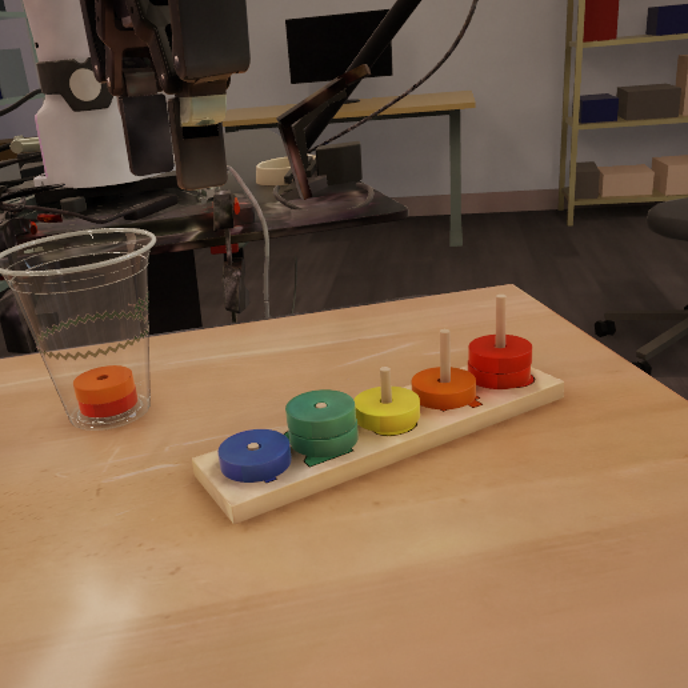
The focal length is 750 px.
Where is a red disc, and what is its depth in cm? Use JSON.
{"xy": [498, 362], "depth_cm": 42.6}
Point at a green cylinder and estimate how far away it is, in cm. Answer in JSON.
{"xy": [322, 447], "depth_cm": 38.0}
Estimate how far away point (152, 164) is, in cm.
37.2
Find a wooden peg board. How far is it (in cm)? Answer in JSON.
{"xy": [311, 475], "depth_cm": 36.8}
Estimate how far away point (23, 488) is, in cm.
40.3
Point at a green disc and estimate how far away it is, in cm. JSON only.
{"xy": [299, 414], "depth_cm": 38.4}
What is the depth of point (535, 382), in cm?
43.9
